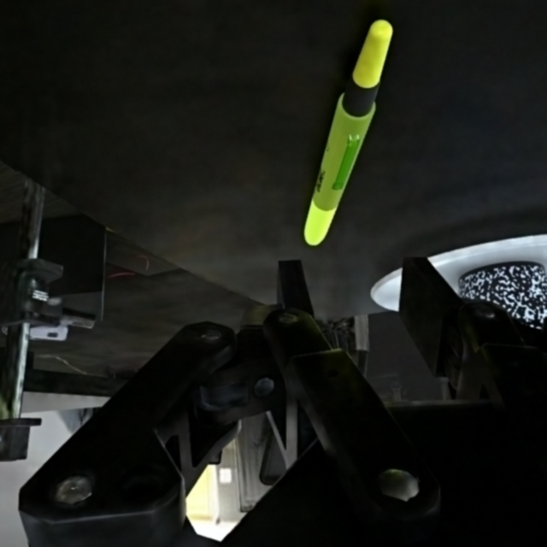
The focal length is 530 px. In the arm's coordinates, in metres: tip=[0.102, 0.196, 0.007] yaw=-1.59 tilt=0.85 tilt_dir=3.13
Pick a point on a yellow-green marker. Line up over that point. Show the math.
Yellow-green marker: at (329, 189)
Spot straight below the gripper: (336, 140)
Offset right in the picture ≈ 0.003 m
Offset up in the picture ≈ -0.036 m
Picture right, in the arm's axes = (cos(yaw), sin(yaw)) = (cos(-1.59), sin(-1.59)) = (-0.019, -1.000)
Picture up, in the arm's axes = (-sin(yaw), cos(yaw)) = (1.000, -0.019)
Move = offset right × picture right + offset up × picture up = 0.003 × (-0.019, -1.000) + (-0.036) × (1.000, -0.019) = (-0.036, -0.002) m
Target = tip + move = (0.102, 0.196) + (-0.036, -0.002) = (0.066, 0.194) m
Length of the move = √((-0.036)² + (-0.002)²) = 0.036 m
Already lined up (within 0.02 m)? 0.036 ≥ 0.02, so no
